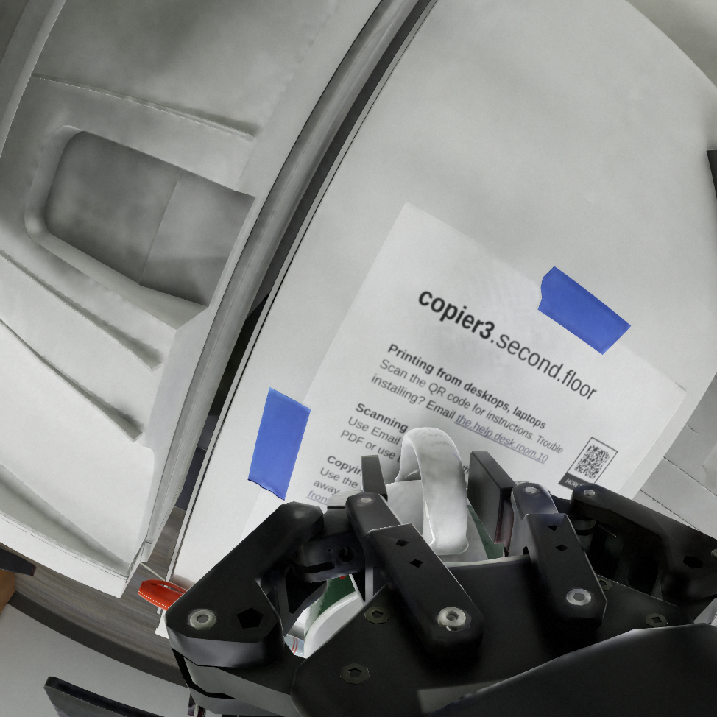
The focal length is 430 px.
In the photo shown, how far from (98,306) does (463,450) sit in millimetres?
194

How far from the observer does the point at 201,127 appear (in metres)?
0.12

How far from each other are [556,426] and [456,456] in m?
0.10

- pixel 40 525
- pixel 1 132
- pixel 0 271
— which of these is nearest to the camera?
pixel 1 132

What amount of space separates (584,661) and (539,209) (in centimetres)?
20.1

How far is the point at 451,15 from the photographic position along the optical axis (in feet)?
0.52

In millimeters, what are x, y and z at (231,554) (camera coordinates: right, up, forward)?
(-30, -46, 92)

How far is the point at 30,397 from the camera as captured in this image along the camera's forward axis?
6.94 inches

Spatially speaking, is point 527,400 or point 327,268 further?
point 527,400

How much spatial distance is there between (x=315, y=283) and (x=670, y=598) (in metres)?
0.18

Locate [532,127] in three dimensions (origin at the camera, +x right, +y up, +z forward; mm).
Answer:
(83, 113, 178)

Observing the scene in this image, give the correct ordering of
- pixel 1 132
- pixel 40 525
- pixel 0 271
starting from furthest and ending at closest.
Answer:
pixel 40 525, pixel 0 271, pixel 1 132

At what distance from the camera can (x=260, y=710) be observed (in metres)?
0.07

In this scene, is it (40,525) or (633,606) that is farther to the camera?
(40,525)

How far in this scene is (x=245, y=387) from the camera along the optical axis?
0.712ft

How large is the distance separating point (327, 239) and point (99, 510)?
0.18m

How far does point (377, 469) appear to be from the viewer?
149 millimetres

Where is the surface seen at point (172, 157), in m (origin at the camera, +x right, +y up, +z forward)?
(-0.060, 0.066, 0.121)

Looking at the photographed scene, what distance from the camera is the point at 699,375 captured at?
8.81 inches

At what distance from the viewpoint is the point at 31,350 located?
14.8 centimetres

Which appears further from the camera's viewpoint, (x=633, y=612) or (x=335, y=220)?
(x=335, y=220)

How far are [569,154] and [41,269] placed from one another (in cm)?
24.4

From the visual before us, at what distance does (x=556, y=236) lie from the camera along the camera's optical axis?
19.6 centimetres
